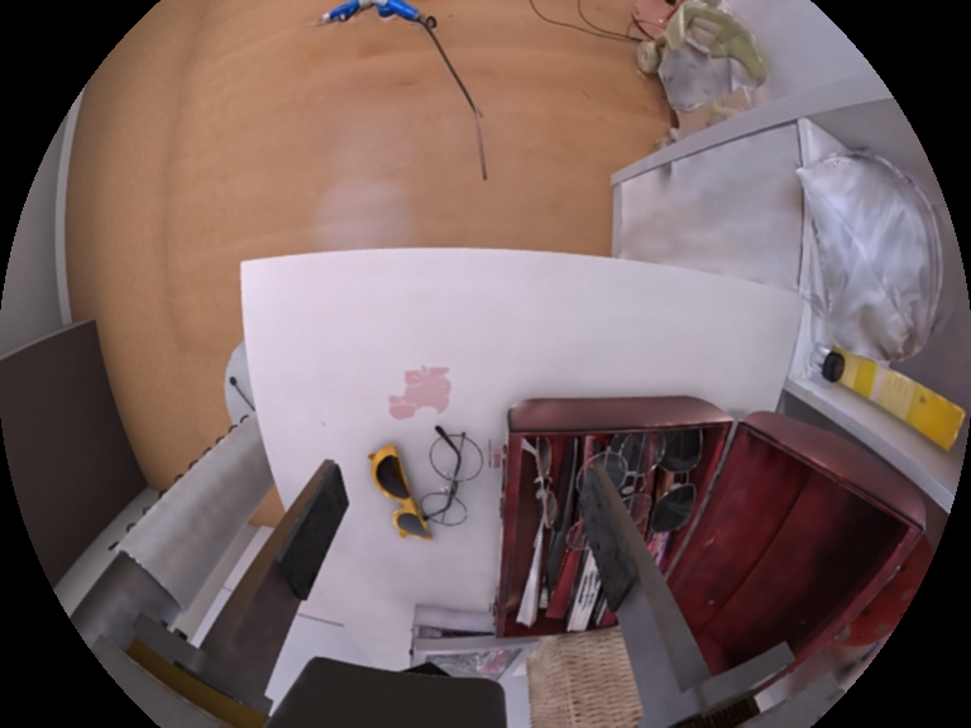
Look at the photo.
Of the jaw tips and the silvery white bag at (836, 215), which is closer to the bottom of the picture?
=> The jaw tips are closer to the bottom edge than the silvery white bag at (836, 215).
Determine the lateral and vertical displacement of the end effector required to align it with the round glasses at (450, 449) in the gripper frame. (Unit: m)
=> The sideways and vertical offset from the gripper's axis to the round glasses at (450, 449) is 0.024 m to the left and 0.096 m down.
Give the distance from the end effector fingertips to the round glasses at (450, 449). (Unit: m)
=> Close to 0.197 m.
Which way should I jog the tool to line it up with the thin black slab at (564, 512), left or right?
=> Hmm, right.
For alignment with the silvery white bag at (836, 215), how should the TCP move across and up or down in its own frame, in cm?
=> It's 38.9 cm to the right and 17.4 cm up.
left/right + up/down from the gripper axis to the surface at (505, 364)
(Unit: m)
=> Aligning the claw with the surface at (505, 364) in the tool frame takes 0.027 m to the right and 0.014 m down.
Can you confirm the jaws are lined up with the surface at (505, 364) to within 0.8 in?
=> no
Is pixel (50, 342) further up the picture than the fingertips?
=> Yes.
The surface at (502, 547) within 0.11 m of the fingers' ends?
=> no
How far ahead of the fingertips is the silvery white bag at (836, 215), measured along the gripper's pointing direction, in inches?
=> Around 5.4 in forward.
